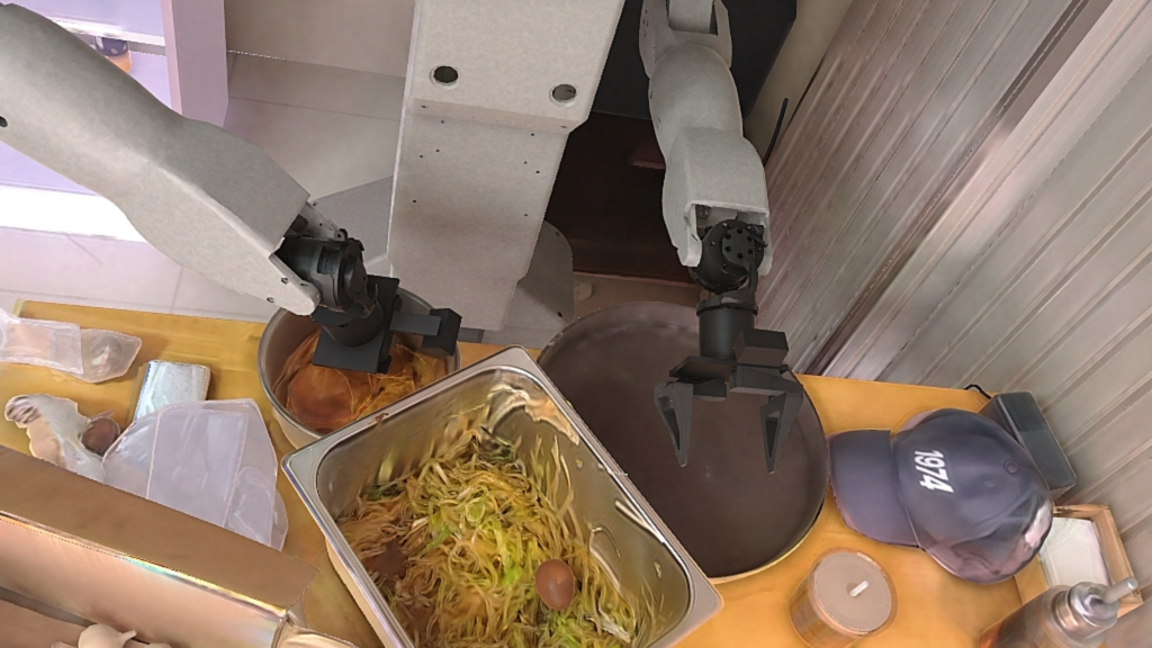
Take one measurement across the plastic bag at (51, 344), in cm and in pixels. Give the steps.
Real span ≈ 13.2 cm
Edge pixels: (3, 334), (131, 363)
Span in the image = sqrt((131 - 3)^2 + (363 - 334)^2) = 131 px
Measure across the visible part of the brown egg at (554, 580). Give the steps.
Real span ≈ 4.7 cm
Edge pixels: (554, 559), (554, 609)
Span in the image = 609 - 559 = 50 px
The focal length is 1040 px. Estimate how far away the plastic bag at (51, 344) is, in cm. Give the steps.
Depth = focal length * real span / span in the image = 1040 * 13.2 / 131 = 104.8 cm
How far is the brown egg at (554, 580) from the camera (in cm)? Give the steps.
Depth = focal length * real span / span in the image = 1040 * 4.7 / 50 = 97.8 cm
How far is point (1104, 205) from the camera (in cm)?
126.4
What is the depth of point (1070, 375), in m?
1.284
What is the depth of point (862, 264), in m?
1.587
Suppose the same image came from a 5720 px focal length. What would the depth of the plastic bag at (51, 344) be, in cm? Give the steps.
Depth = focal length * real span / span in the image = 5720 * 13.2 / 131 = 576.4 cm
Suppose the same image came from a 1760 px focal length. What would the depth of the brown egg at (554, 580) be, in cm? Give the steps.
Depth = focal length * real span / span in the image = 1760 * 4.7 / 50 = 165.4 cm
